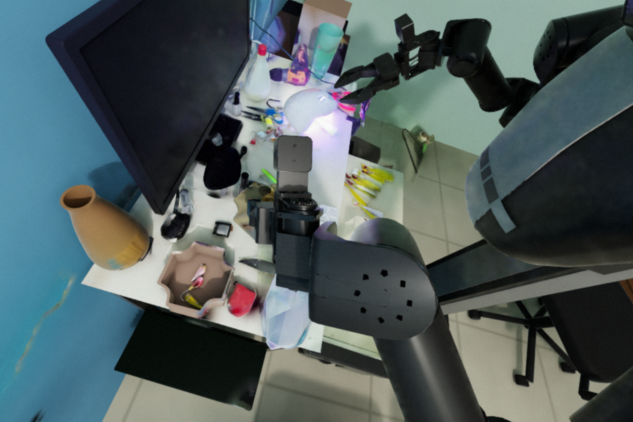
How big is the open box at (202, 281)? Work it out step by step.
Physical size ~ 13.4 cm
Edge pixels: (163, 268), (228, 290)
Apparent size = sqrt((228 - 163)**2 + (290 - 268)**2) = 69 px
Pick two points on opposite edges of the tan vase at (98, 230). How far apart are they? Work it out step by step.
Physical size ~ 10.0 cm
Edge pixels: (84, 250), (117, 206)
Apparent size = sqrt((117 - 84)**2 + (250 - 206)**2) = 55 px
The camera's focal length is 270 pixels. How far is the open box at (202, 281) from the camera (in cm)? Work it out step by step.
Distance = focal length * physical size / apparent size = 270 * 13.4 / 69 = 52.4 cm
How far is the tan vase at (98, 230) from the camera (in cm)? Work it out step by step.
Distance = focal length * physical size / apparent size = 270 * 10.0 / 55 = 49.1 cm
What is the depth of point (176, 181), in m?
0.58
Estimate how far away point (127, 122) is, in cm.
38.0
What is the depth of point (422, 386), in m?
0.24
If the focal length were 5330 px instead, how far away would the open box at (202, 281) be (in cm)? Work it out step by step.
Distance = focal length * physical size / apparent size = 5330 * 13.4 / 69 = 1035.1 cm
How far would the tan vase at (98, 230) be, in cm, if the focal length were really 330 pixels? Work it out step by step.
Distance = focal length * physical size / apparent size = 330 * 10.0 / 55 = 60.0 cm
